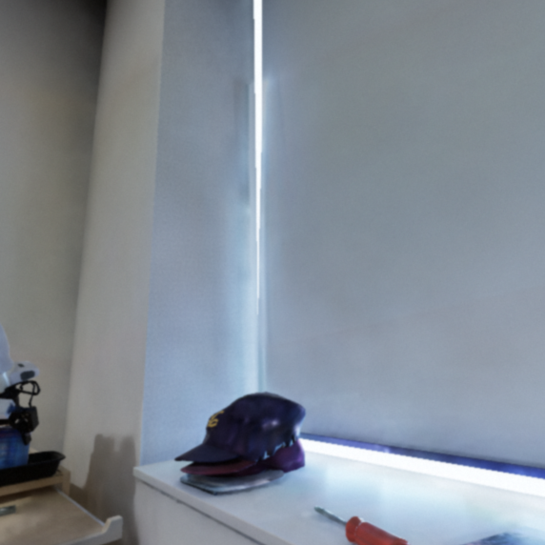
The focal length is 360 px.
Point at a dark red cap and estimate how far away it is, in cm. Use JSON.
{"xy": [203, 473], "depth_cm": 63.3}
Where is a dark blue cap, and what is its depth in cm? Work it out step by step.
Position in the image: (263, 435)
Edges: (239, 397), (240, 459)
Apparent size = √((240 − 239)² + (459 − 397)²) = 62 px
Physical size ≈ 11.7 cm
Distance from the camera = focal length × physical size ÷ apparent size = 360 × 11.7 ÷ 62 = 67.9 cm
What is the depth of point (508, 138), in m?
0.657
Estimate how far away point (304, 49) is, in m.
1.151
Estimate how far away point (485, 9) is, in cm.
71.9
